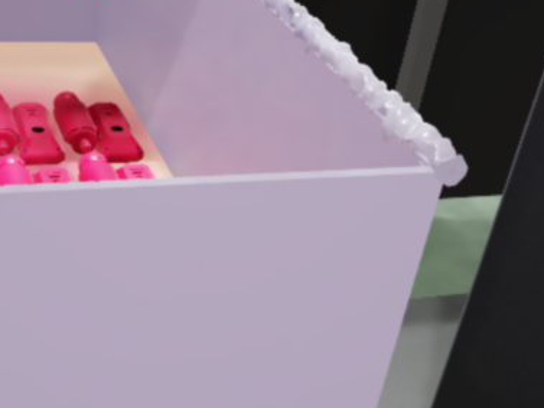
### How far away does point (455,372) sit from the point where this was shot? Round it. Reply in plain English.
It's roughly 0.79 m from the lens.

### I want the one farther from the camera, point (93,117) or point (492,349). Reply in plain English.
That would be point (93,117).

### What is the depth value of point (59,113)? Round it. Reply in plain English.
That's 0.87 m.

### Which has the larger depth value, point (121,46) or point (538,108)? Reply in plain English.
Point (121,46) is the more distant one.

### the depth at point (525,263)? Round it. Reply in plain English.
0.69 m or so.

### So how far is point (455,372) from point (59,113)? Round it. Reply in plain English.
Estimated: 0.42 m.

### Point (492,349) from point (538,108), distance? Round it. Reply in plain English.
That's roughly 0.19 m.

